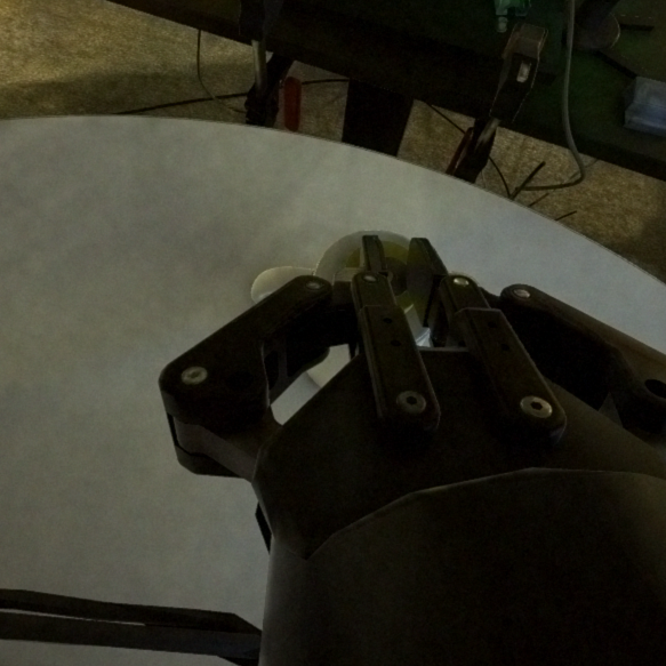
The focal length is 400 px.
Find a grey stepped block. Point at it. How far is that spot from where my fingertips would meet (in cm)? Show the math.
Where the fingertips would meet: at (392, 255), depth ≈ 17.4 cm
Grey stepped block: at (660, 98), depth ≈ 35.4 cm
Forward = object depth − fingertip depth = 35.4 − 17.4 = 18.0 cm
Right of the fingertips ≈ 26.0 cm
Down from the fingertips ≈ -15.4 cm
Total distance = √(forward² + right² + down²) = √(18.0² + 26.0² + (-15.4)²) = 35.2 cm
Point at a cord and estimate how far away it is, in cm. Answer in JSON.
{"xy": [583, 173], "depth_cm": 35.5}
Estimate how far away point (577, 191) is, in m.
1.268
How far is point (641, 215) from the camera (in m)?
1.254
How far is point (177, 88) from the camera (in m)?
1.285
